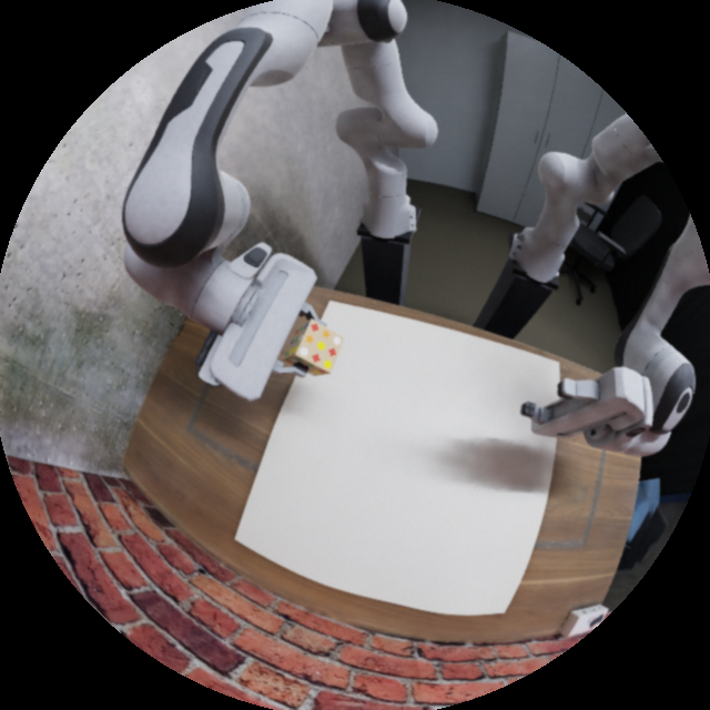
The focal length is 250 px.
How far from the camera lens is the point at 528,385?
0.48m

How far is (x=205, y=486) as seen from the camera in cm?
45.5

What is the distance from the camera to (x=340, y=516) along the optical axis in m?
0.41

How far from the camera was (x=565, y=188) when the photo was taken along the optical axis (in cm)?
32.0

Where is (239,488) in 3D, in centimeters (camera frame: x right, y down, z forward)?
(-25.2, 29.1, 45.2)

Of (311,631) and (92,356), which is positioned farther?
(92,356)

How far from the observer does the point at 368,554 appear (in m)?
0.37

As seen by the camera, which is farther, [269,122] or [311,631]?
[269,122]

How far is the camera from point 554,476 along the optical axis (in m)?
0.39

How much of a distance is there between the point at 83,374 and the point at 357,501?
2.351 feet

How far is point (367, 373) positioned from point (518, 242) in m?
0.68

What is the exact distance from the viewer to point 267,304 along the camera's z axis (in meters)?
0.30

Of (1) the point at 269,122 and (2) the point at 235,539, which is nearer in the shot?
(2) the point at 235,539

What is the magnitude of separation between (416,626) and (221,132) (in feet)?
2.60

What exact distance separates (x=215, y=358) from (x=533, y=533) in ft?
2.13

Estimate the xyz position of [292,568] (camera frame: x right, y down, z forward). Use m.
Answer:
(-0.125, 0.426, 0.362)

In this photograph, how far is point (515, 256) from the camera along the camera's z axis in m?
0.63

